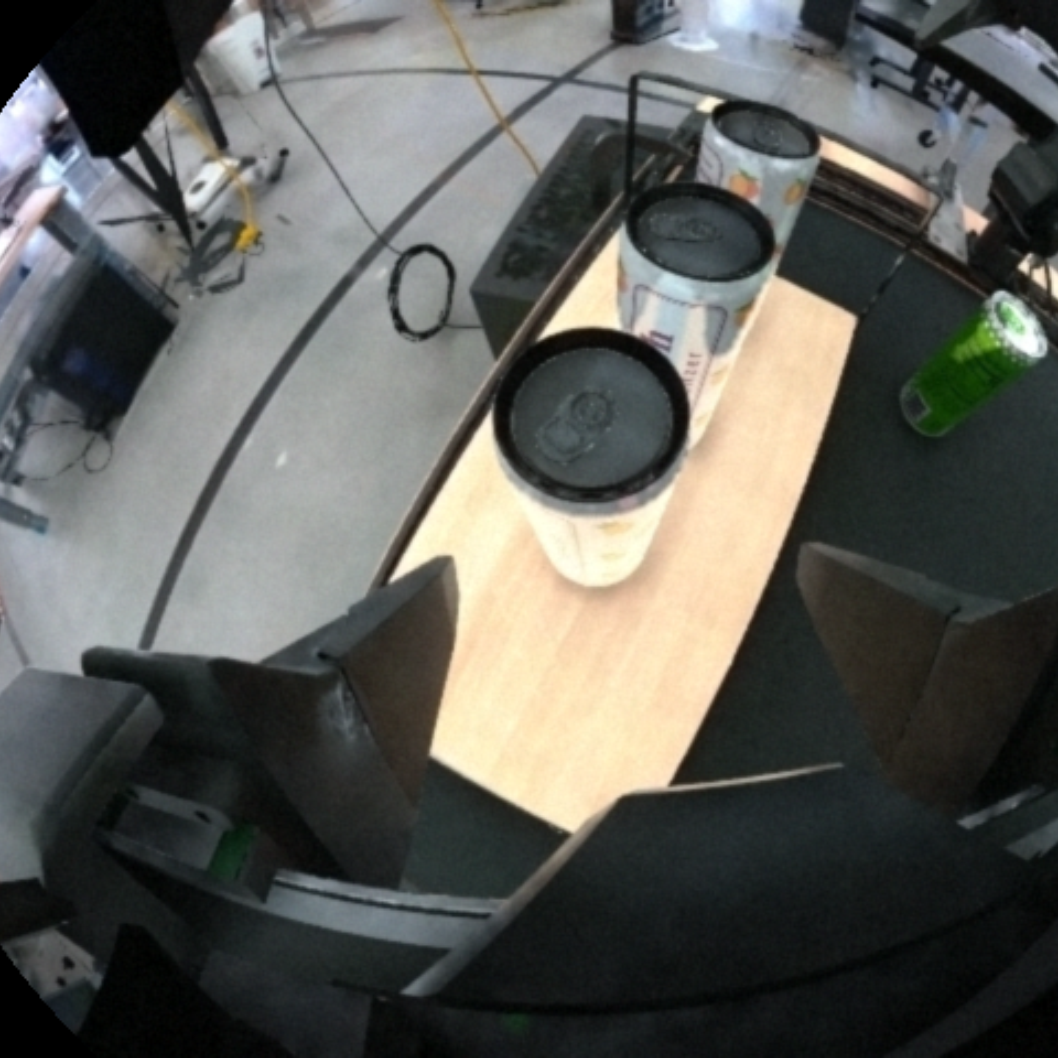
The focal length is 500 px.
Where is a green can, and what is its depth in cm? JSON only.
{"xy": [973, 373], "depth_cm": 25.5}
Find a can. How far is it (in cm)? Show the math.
Pixel: (589, 448)
Opposite edges: (513, 493), (689, 405)
Size in pixels = √((689 - 513)² + (493 - 405)²) = 197 px
True size ≈ 5.4 cm
Depth = focal length · true size / size in pixels = 500 · 5.4 / 197 = 13.7 cm
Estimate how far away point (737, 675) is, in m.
0.30
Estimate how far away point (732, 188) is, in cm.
18.8
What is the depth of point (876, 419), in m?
0.35
